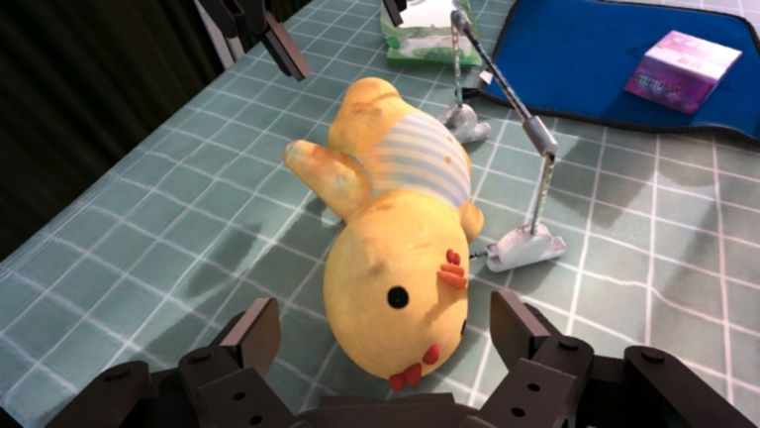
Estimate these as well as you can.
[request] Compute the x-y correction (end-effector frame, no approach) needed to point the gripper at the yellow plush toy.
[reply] right by 0.5 centimetres / up by 2.6 centimetres
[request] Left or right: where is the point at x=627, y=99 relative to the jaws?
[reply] right
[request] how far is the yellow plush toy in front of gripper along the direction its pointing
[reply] 5.2 centimetres
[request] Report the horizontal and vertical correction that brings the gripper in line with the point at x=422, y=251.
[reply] right by 2.0 centimetres / up by 1.4 centimetres
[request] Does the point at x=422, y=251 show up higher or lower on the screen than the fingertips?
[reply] higher
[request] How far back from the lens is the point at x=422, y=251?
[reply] 18.6 centimetres
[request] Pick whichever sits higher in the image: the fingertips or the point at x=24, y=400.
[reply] the fingertips
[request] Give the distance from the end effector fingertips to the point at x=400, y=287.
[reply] 2.7 centimetres
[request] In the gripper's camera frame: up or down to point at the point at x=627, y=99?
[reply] up
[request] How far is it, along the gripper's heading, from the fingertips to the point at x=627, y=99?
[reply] 25.9 centimetres
